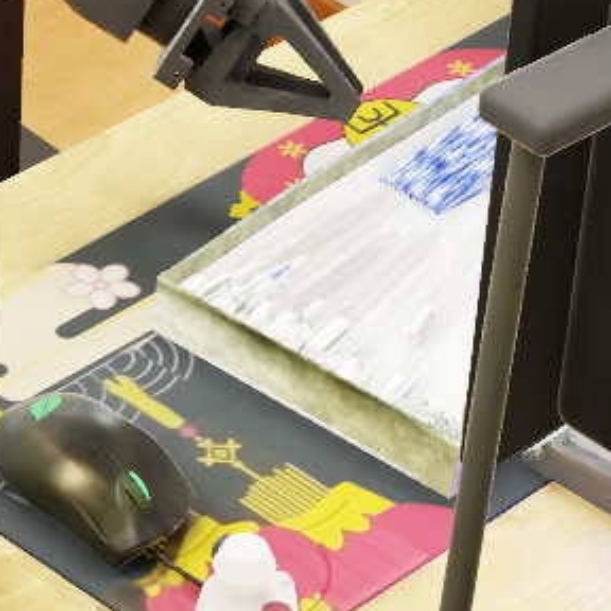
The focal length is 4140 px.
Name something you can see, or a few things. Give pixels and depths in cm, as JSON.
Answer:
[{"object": "black mouse", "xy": [128, 514], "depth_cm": 199.3}]

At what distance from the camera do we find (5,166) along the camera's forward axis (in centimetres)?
284.9

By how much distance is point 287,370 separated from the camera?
2.097 m

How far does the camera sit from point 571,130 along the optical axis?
1608mm

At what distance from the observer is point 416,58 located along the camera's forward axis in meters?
2.377

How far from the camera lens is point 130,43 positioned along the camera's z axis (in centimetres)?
381.8

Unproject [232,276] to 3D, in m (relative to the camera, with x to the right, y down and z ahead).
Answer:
(-0.038, -0.015, 2.150)

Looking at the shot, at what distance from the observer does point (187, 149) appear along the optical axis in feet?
7.510

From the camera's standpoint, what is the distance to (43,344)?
2.136 m

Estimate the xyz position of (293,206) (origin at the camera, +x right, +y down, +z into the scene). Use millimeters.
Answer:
(-6, -53, 2211)

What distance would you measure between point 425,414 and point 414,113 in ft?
0.752

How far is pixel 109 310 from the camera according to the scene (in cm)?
216.3

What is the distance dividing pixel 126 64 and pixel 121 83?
0.032 metres

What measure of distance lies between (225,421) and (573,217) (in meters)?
0.376
